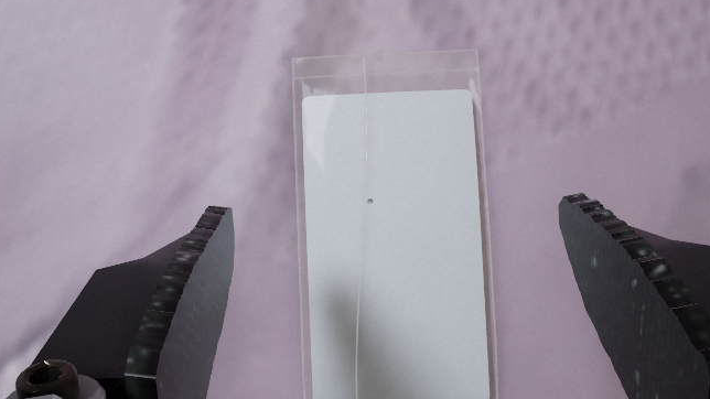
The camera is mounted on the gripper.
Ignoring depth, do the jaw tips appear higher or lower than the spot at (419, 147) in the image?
lower
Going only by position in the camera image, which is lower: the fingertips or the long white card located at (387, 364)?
the long white card located at (387, 364)
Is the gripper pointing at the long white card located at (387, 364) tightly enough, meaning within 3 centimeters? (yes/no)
no
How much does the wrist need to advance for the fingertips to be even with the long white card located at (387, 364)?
2.2 centimeters
